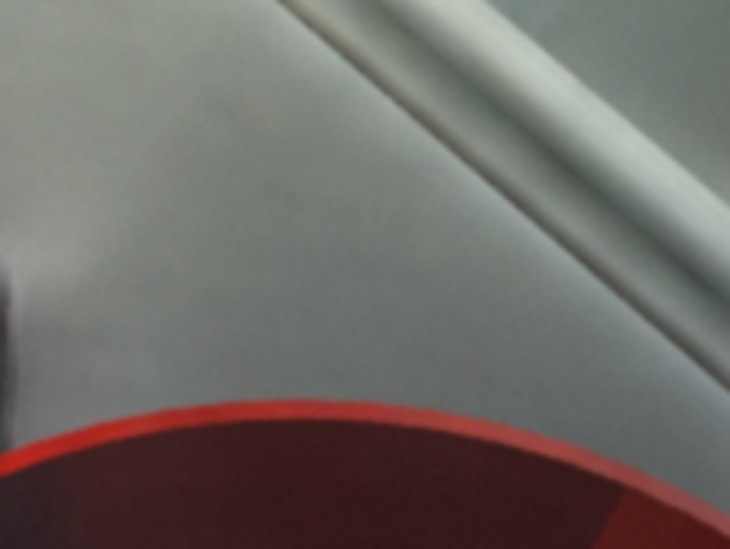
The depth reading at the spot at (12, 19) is 17.4 inches.
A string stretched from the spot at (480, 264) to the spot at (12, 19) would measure 2.6 inches.
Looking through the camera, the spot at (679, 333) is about 16.8 inches away.
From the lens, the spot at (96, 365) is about 16.7 inches away.
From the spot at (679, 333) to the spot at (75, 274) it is 2.8 inches.
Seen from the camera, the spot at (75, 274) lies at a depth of 16.9 inches.
